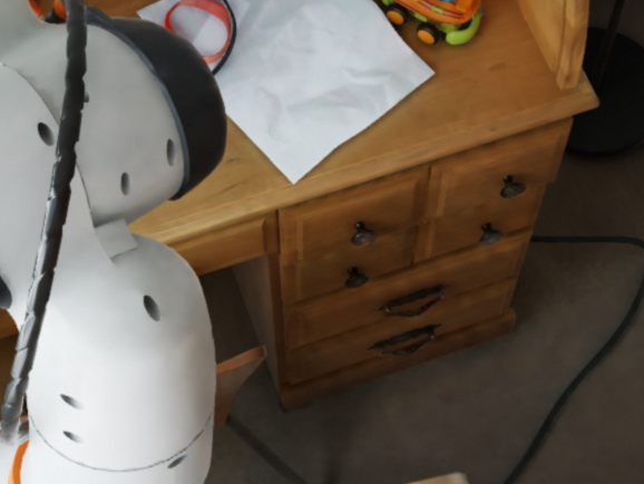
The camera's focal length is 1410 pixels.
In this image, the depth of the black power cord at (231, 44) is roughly 1.55m.
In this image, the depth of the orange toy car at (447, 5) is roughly 1.55m.
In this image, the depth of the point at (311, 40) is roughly 1.58m.
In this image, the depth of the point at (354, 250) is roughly 1.71m.
